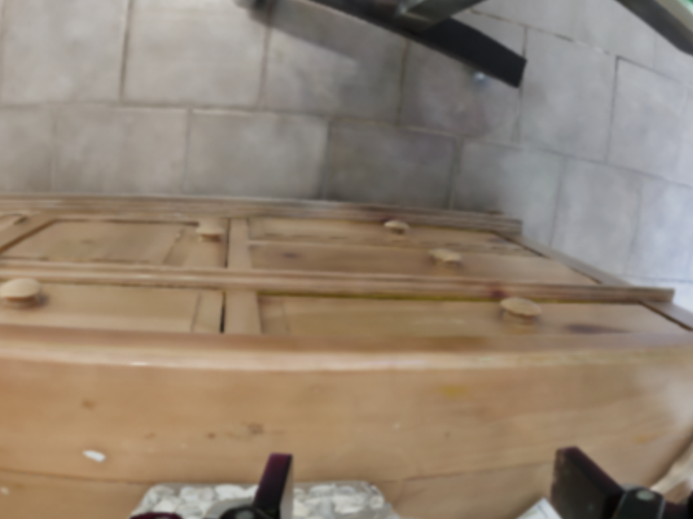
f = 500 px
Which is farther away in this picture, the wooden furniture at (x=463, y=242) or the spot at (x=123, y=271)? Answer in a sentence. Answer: Between the wooden furniture at (x=463, y=242) and the spot at (x=123, y=271), the more distant from the lens is the wooden furniture at (x=463, y=242).
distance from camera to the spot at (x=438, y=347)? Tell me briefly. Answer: Measured from the camera, the spot at (x=438, y=347) is 30.1cm away.
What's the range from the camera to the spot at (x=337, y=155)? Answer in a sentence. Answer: In this image, the depth of the spot at (x=337, y=155) is roughly 111.4cm.
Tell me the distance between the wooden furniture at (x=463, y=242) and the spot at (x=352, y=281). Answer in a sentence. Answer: A string stretched from the wooden furniture at (x=463, y=242) to the spot at (x=352, y=281) would measure 39.8cm.
